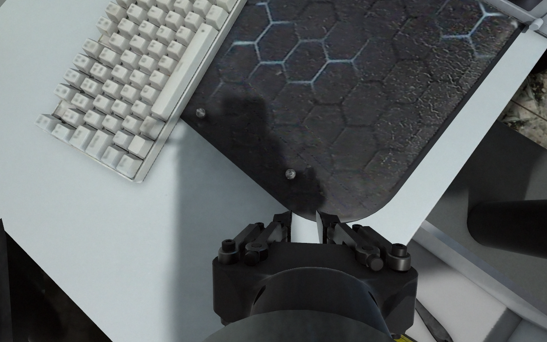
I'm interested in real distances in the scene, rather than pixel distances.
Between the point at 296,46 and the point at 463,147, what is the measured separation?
21.2cm

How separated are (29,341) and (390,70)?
0.803 meters

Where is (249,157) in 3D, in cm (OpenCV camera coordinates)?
(-2.7, -1.5, 30.3)

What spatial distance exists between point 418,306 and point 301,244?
39.2 cm

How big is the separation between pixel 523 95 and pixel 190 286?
139.1 centimetres

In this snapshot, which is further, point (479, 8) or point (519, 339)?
point (519, 339)

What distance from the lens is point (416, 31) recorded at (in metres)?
0.302

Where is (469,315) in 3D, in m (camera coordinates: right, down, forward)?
(0.308, 0.226, 0.425)

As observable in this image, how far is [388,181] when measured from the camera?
28.3cm

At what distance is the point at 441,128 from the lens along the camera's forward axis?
28.5cm

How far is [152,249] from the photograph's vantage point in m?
0.302

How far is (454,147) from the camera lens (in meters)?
0.283

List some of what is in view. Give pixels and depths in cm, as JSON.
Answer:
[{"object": "white keyboard", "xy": [106, 94], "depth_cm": 30.2}]

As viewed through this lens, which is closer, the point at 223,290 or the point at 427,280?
the point at 223,290

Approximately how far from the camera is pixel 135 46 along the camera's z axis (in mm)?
297

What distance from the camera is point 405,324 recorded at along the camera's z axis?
0.379 ft

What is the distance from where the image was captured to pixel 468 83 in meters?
0.288
